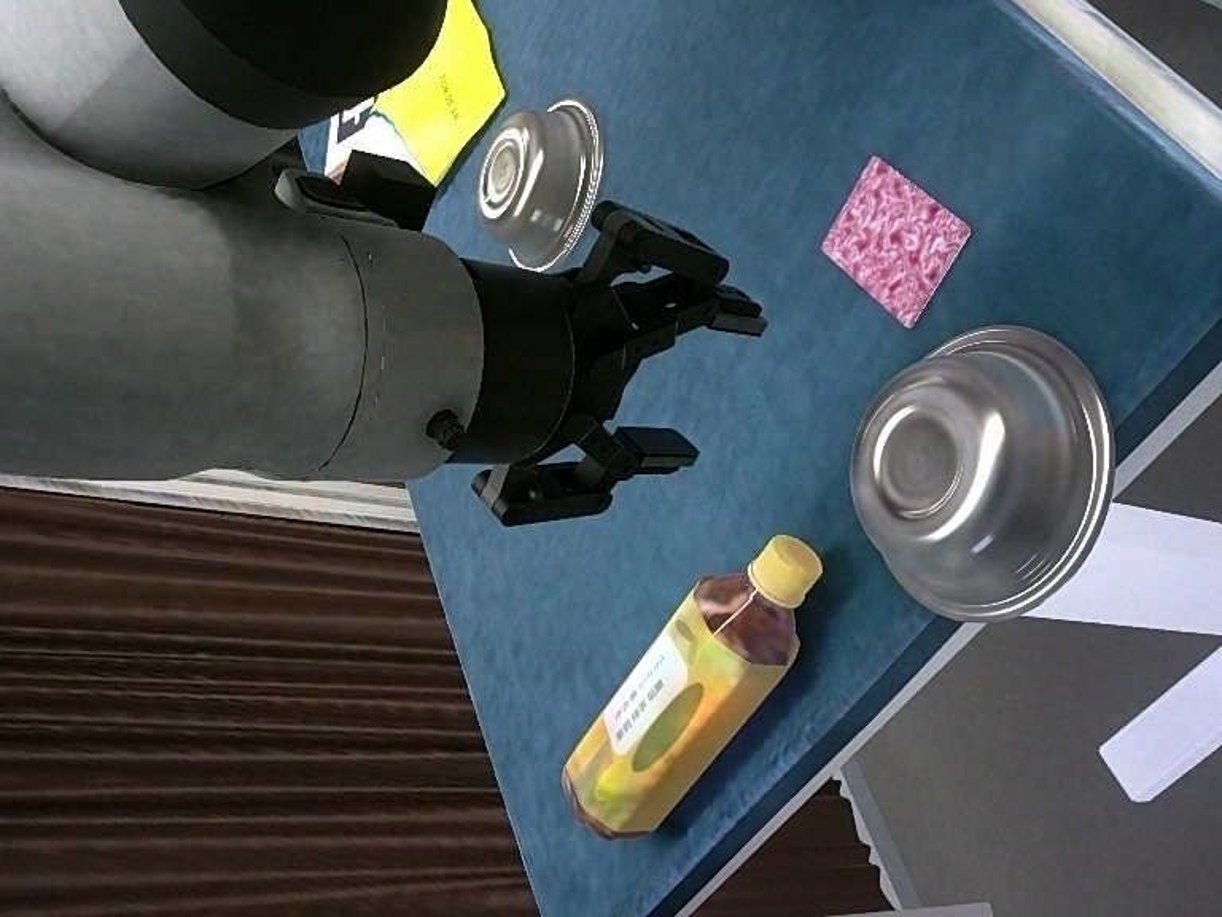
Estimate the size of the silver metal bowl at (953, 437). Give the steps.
True size ~ 11.4 cm
Edge pixels: (878, 549), (1104, 399)
Size in the image = sqrt((1104 - 878)**2 + (549 - 399)**2) = 271 px
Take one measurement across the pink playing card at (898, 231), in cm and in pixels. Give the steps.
True size ~ 5.7 cm
Edge pixels: (859, 284), (927, 194)
Size in the image = sqrt((927 - 859)**2 + (284 - 194)**2) = 113 px
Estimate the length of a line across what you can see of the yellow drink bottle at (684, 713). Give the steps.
True size ~ 6.3 cm
Edge pixels: (630, 673), (725, 744)
Size in the image = sqrt((725 - 630)**2 + (744 - 673)**2) = 119 px
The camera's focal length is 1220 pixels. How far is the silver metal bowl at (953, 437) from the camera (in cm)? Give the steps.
Distance from the camera = focal length * true size / size in the image = 1220 * 11.4 / 271 = 51.3 cm
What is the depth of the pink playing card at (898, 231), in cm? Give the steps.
Distance from the camera = focal length * true size / size in the image = 1220 * 5.7 / 113 = 61.5 cm
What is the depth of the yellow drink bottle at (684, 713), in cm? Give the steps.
Distance from the camera = focal length * true size / size in the image = 1220 * 6.3 / 119 = 64.6 cm
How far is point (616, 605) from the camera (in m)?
0.779
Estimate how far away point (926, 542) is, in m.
0.524
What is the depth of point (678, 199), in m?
0.782
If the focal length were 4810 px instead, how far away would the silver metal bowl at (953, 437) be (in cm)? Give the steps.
Distance from the camera = focal length * true size / size in the image = 4810 * 11.4 / 271 = 202.3 cm
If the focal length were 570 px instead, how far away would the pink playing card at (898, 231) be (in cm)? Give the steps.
Distance from the camera = focal length * true size / size in the image = 570 * 5.7 / 113 = 28.8 cm
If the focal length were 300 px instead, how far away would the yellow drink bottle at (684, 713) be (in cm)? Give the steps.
Distance from the camera = focal length * true size / size in the image = 300 * 6.3 / 119 = 15.9 cm
